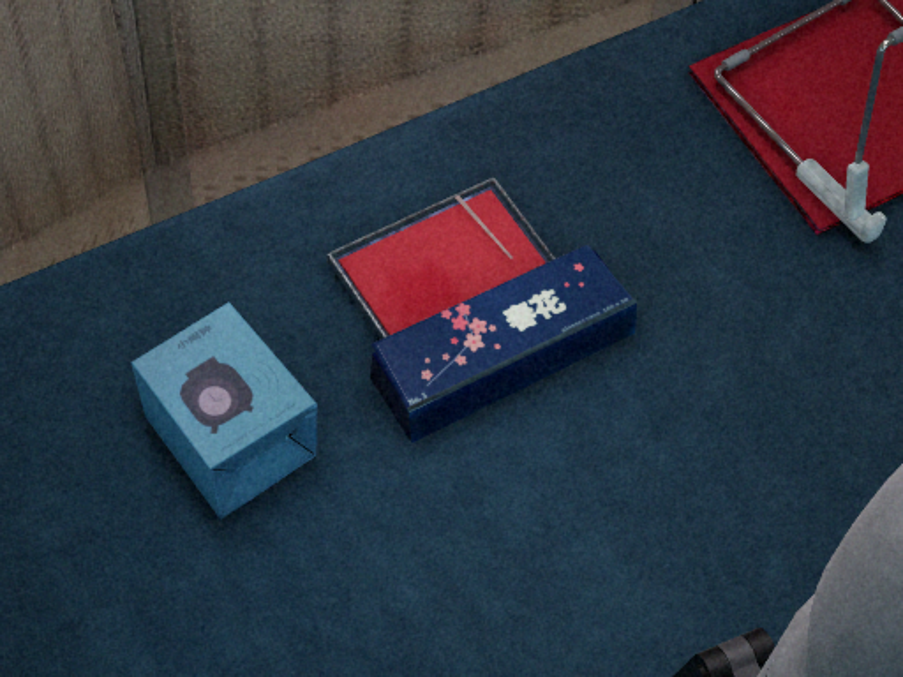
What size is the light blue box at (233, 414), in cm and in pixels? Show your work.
True size ≈ 10.7 cm
Endpoints: (178, 333), (278, 480)
Size in pixels = √((278 - 178)² + (480 - 333)²) = 178 px
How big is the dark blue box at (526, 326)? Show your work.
True size ≈ 16.7 cm
Endpoints: (382, 398), (618, 281)
Size in pixels = √((618 - 382)² + (398 - 281)²) = 263 px
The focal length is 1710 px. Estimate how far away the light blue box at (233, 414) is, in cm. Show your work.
Distance = focal length × true size / size in pixels = 1710 × 10.7 / 178 = 102.8 cm
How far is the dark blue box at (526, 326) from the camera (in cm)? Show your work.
Distance = focal length × true size / size in pixels = 1710 × 16.7 / 263 = 108.6 cm
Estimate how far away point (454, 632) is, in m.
0.988
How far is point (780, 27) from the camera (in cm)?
123.0
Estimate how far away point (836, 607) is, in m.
0.381
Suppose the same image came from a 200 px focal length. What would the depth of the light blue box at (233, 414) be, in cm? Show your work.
Distance = focal length × true size / size in pixels = 200 × 10.7 / 178 = 12.0 cm
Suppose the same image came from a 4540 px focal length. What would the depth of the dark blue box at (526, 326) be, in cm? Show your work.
Distance = focal length × true size / size in pixels = 4540 × 16.7 / 263 = 288.3 cm
